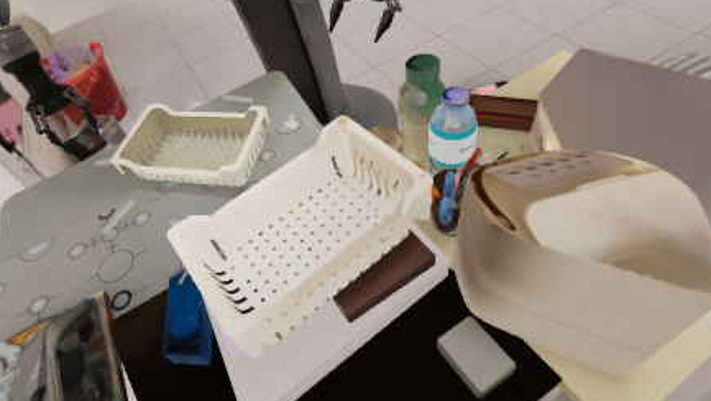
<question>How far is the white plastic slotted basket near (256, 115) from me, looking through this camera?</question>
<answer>Maybe 895 millimetres.</answer>
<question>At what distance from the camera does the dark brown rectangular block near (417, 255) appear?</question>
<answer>Looks like 611 millimetres.</answer>
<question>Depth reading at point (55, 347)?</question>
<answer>About 662 millimetres.</answer>
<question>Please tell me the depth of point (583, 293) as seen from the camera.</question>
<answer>About 465 millimetres from the camera.</answer>
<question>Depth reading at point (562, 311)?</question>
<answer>Depth: 508 millimetres.</answer>
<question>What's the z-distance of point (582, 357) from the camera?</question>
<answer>Point (582, 357) sits about 570 millimetres away.</answer>
